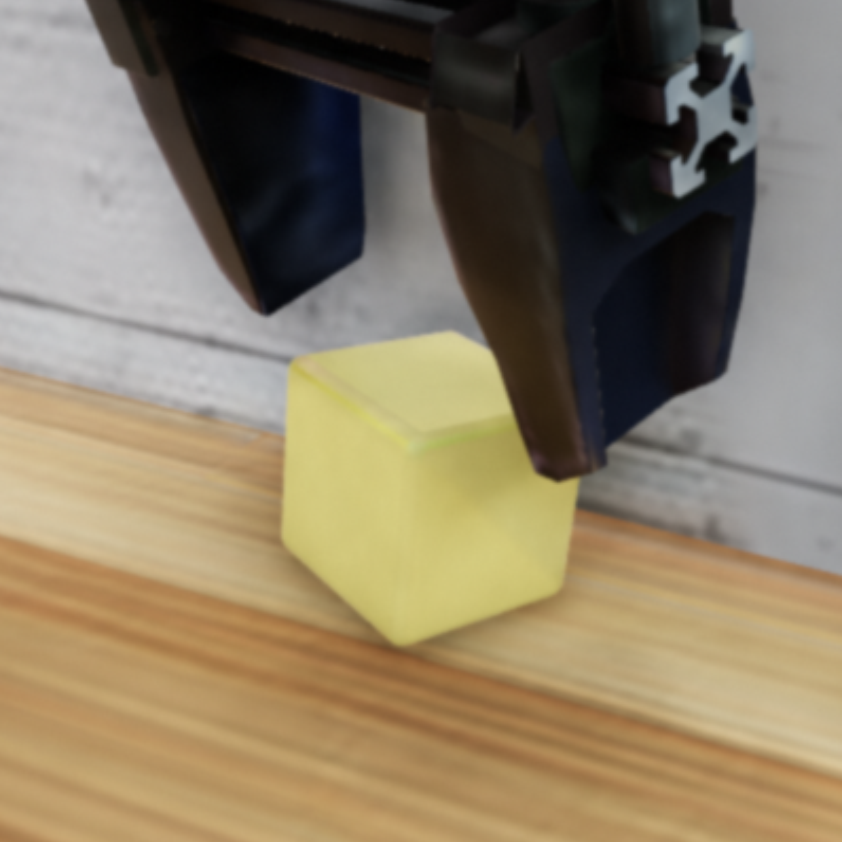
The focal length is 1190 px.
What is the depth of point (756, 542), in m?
0.182
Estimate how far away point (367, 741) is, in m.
0.134
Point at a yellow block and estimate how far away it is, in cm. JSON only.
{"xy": [371, 504], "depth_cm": 14.8}
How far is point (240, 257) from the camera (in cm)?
16.4
